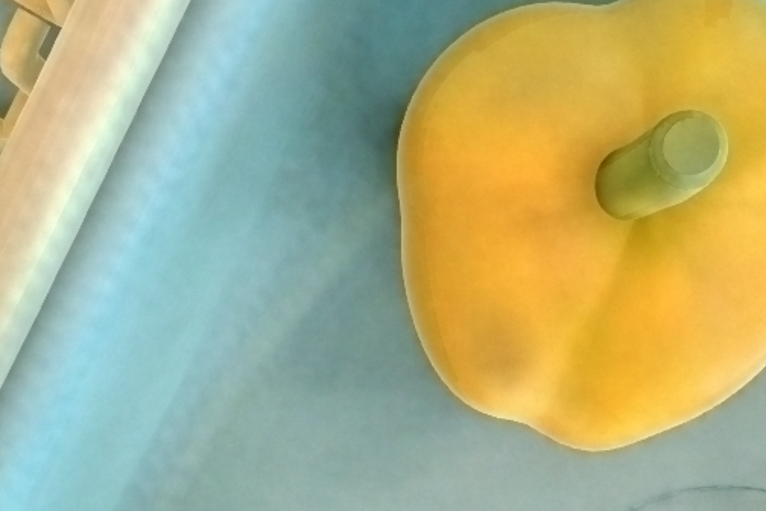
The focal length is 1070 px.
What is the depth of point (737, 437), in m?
0.165
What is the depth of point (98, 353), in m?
0.117
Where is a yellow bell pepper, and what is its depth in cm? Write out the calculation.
Location: (660, 212)
Edge pixels: (609, 4), (674, 427)
Apparent span = √((674 - 609)² + (427 - 4)²) = 428 px
Real span ≈ 4.4 cm
Distance from the camera = focal length × real span / apparent span = 1070 × 4.4 / 428 = 11.0 cm
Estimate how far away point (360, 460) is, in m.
0.167
